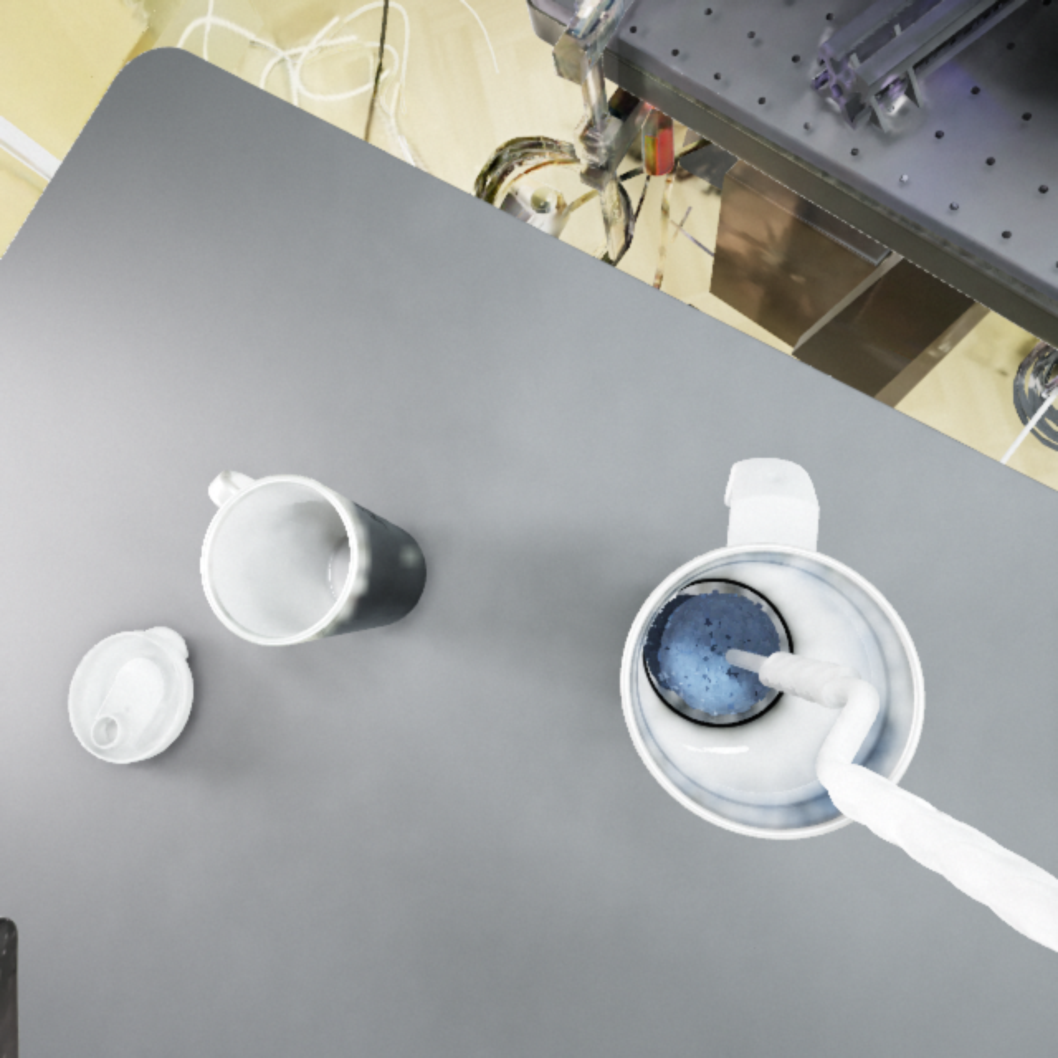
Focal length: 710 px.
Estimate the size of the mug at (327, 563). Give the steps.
Real size ≈ 13.4 cm
Edges: (201, 554), (426, 571)
Size in pixels = √((426 - 201)² + (571 - 554)²) = 226 px
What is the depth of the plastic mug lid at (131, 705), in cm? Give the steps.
Real size ≈ 8.6 cm
Edges: (120, 633), (141, 760)
Size in pixels = √((141 - 120)² + (760 - 633)²) = 129 px
Distance from the camera = focal length · real size / size in pixels = 710 · 8.6 / 129 = 47.3 cm
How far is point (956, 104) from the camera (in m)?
0.386
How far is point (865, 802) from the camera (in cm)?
16.5
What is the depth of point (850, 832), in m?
0.400
